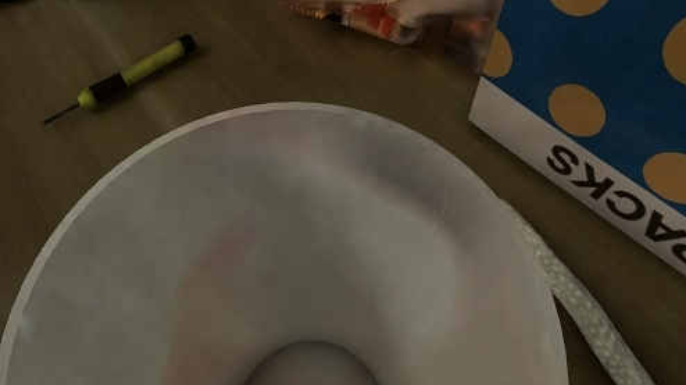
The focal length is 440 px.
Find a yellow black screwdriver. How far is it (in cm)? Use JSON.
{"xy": [90, 99], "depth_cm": 27.6}
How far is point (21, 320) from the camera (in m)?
0.068
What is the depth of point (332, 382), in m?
0.167
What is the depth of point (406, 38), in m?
0.288
